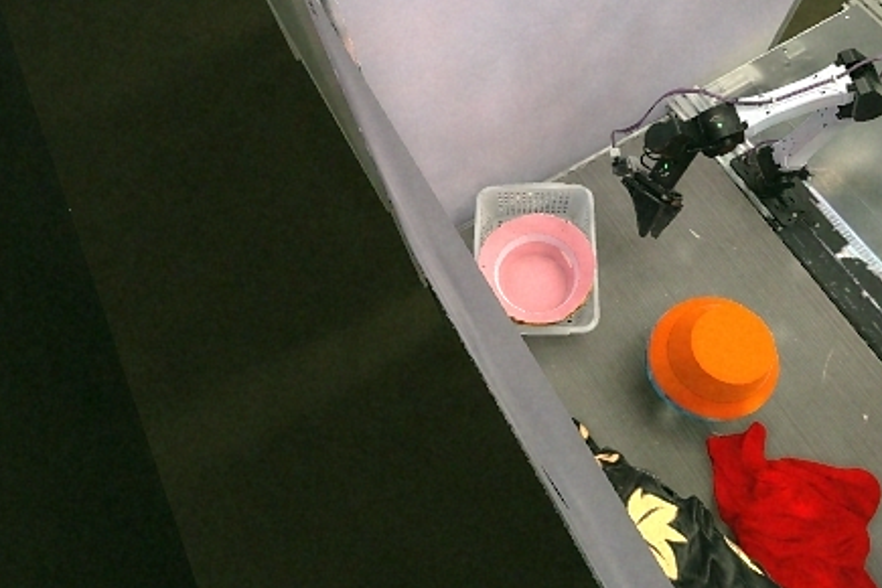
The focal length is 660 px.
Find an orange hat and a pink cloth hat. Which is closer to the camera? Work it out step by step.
Orange hat: at (730, 361), depth ≈ 115.2 cm
Pink cloth hat: at (524, 274), depth ≈ 150.5 cm
Depths: 115.2 < 150.5
Closer to the camera: orange hat
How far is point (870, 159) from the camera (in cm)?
152.1
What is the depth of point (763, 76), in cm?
163.7
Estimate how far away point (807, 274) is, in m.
1.453
